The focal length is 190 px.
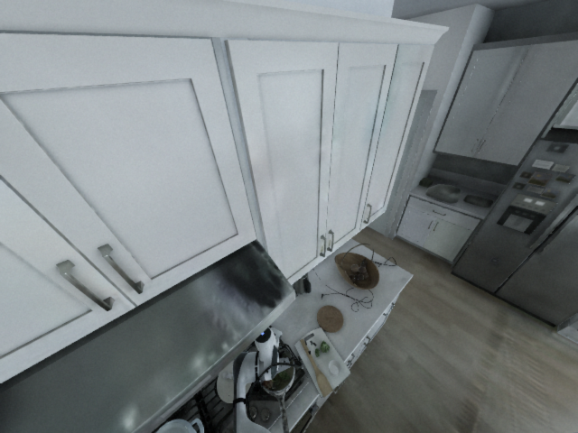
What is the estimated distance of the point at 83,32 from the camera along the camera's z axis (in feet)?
0.933

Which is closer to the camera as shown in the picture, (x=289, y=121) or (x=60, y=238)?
(x=60, y=238)

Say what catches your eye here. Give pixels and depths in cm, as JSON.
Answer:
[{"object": "round cork trivet", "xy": [331, 316], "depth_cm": 135.7}, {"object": "wooden bowl", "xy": [347, 262], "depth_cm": 172.1}, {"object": "cabinet door", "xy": [105, 183], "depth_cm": 36.6}, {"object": "cutting board", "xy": [335, 381], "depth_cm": 107.2}]

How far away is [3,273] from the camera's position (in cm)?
33.1

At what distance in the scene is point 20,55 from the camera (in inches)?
9.90

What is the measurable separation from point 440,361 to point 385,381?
1.987 feet

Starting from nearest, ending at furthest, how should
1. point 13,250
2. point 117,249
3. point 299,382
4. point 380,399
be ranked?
point 13,250 → point 117,249 → point 299,382 → point 380,399

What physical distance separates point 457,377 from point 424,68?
253.7 cm

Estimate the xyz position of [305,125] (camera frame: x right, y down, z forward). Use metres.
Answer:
(0.054, -0.295, 0.618)

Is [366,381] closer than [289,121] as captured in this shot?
No

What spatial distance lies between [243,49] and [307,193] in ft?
1.586

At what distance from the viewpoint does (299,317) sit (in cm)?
137.6

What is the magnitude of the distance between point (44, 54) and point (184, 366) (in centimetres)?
62.8

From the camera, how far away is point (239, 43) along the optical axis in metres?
0.401

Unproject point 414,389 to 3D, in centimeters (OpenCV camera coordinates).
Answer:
(113.1, 156.4, 171.8)

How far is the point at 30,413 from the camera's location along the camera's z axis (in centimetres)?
38.2

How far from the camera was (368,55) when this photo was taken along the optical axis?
652mm

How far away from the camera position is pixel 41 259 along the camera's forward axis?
1.141 ft
